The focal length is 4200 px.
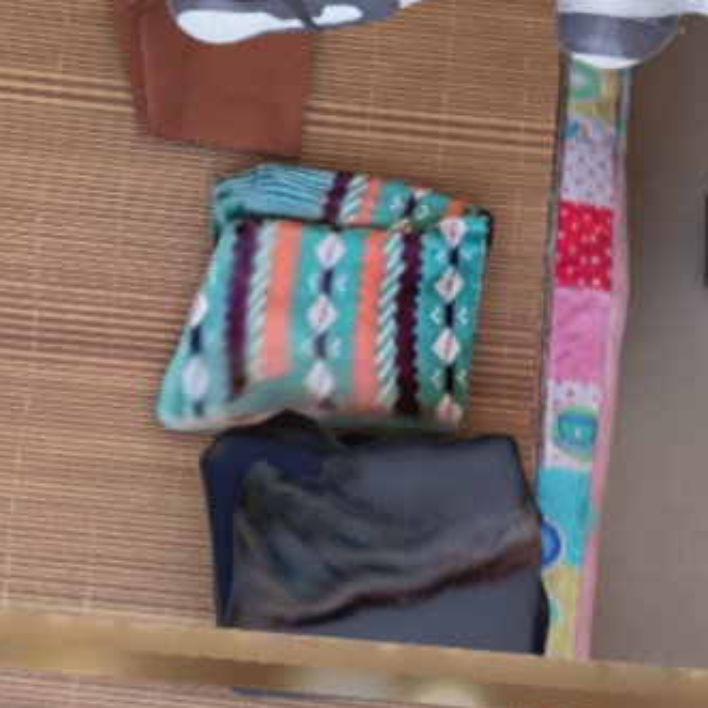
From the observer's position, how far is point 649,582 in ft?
16.236

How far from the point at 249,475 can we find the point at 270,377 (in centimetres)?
15.7

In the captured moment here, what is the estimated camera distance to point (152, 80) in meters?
4.425

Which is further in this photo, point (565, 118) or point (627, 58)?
point (565, 118)

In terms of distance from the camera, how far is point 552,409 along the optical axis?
173.91 inches

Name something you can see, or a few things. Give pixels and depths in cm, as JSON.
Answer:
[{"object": "folded dark jumper", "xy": [291, 441], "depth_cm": 422.8}, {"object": "teal patterned sweater", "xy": [362, 328], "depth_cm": 435.9}]

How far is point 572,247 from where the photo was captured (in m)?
4.467

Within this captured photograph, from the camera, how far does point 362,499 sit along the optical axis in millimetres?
4233

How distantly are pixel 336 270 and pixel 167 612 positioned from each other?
397 millimetres

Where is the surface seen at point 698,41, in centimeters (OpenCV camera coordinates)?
(42.0, -38.1, 513.1)

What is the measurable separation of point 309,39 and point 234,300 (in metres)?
0.312

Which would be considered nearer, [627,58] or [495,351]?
[627,58]

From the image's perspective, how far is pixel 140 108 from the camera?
4459 millimetres

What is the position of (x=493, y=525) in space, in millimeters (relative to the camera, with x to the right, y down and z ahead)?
(139, 172, 4216)

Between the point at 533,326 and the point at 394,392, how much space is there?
189 millimetres

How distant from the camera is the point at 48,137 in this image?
14.602 feet

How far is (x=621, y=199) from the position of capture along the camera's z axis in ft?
14.834
